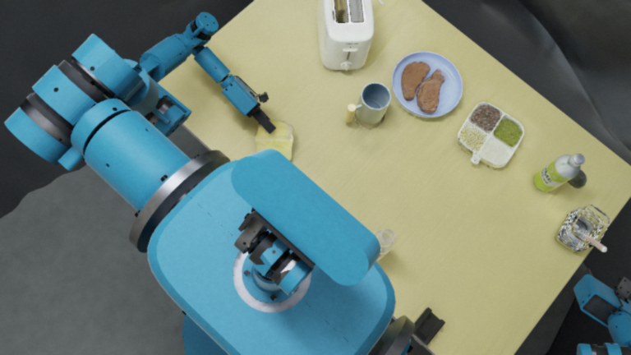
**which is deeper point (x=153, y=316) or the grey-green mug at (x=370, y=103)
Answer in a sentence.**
Of point (x=153, y=316) and the grey-green mug at (x=370, y=103), the one with the larger depth is point (x=153, y=316).

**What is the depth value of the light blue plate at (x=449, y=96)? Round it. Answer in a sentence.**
From the lens, the light blue plate at (x=449, y=96) is about 5 feet away.

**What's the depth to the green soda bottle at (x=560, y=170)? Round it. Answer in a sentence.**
Relative to the camera, the green soda bottle at (x=560, y=170) sits at a depth of 5 feet.

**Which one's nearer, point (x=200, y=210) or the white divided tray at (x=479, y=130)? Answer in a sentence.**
The nearer to the camera, of point (x=200, y=210) and the white divided tray at (x=479, y=130), is point (x=200, y=210).

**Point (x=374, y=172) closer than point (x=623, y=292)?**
no

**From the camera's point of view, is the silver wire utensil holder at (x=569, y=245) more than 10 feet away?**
no

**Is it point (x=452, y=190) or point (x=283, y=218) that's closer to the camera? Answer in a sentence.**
Between point (x=283, y=218) and point (x=452, y=190), the nearer to the camera turns out to be point (x=283, y=218).

